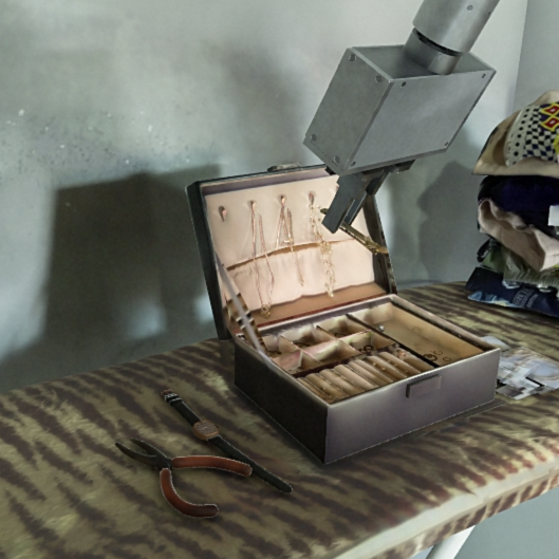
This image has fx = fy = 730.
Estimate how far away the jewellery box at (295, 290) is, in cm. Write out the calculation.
Real size ≈ 31.0 cm
Opposite edges: (194, 181), (423, 426)
Size in pixels = √((423 − 194)² + (426 − 181)²) = 335 px
Distance from the camera = focal length × real size / size in pixels = 730 × 31.0 / 335 = 67.6 cm
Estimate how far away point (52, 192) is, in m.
0.768
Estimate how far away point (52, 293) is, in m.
0.800
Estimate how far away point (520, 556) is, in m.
1.439
